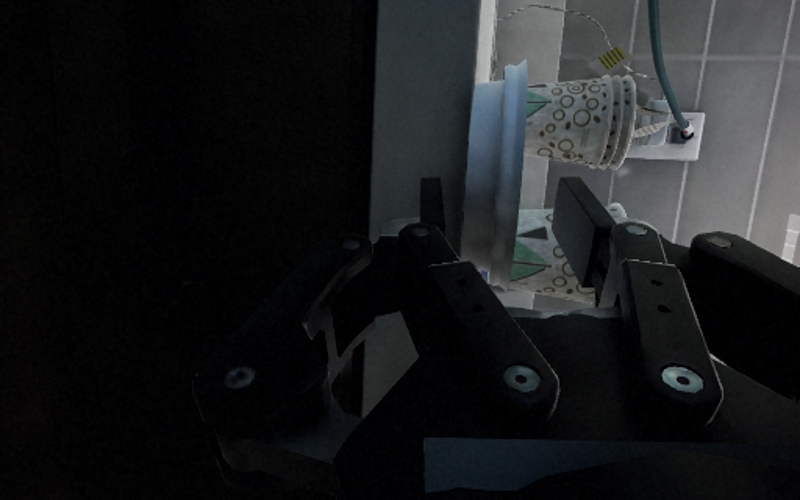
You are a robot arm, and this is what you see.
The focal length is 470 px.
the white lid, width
0.020m.
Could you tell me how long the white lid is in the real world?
0.072m.
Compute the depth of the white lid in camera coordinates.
0.160m.
